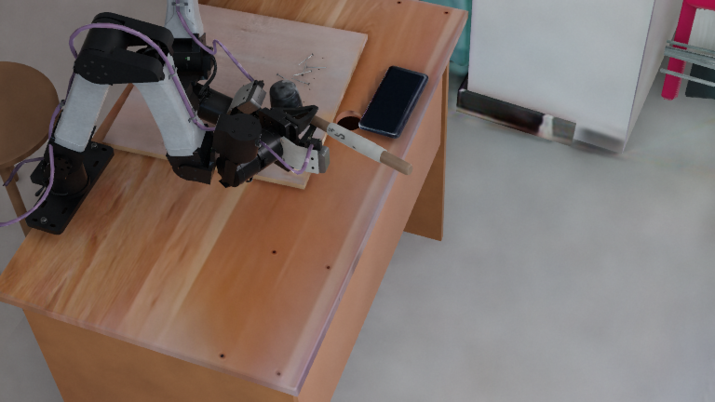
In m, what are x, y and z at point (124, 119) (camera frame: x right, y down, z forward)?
(-0.428, -0.150, 2.240)

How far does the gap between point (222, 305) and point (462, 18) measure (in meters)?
0.790

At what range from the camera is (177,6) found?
2066 millimetres

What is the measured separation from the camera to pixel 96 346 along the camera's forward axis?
209.7 cm

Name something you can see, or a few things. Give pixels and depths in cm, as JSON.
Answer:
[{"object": "rubber mallet", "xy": [356, 144], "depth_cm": 201.5}, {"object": "black phone", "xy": [384, 110], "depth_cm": 222.9}]

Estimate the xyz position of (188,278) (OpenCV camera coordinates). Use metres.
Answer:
(-0.281, 0.129, 2.028)

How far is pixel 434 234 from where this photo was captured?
2933 millimetres

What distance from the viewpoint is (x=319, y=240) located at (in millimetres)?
2069

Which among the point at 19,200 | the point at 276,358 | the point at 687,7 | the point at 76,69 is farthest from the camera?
the point at 687,7

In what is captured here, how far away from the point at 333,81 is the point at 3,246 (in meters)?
1.130

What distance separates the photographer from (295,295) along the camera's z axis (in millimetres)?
2000

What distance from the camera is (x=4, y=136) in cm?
260.1

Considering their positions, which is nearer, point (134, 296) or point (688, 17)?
point (134, 296)

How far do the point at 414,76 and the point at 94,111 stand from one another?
64.1 cm

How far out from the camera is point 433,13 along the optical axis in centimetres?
240.7

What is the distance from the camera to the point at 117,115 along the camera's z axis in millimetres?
2247

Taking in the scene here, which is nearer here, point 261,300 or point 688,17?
point 261,300

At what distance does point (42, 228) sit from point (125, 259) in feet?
0.488
